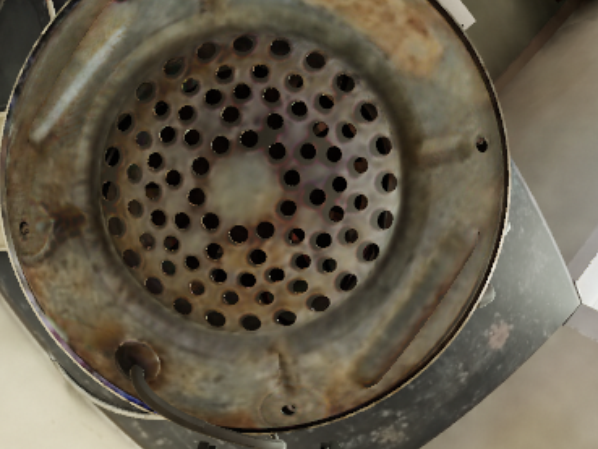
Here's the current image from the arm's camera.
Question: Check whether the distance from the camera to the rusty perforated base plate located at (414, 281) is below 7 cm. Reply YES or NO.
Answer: NO.

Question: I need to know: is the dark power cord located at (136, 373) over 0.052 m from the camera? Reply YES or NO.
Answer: YES.

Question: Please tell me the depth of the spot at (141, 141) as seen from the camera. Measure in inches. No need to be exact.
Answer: 8 in from the camera.

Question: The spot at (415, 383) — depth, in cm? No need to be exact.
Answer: Looks like 30 cm.

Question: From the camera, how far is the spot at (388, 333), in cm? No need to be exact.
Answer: The camera is 12 cm from the spot at (388, 333).

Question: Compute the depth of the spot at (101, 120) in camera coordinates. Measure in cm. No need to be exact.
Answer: Looks like 10 cm.

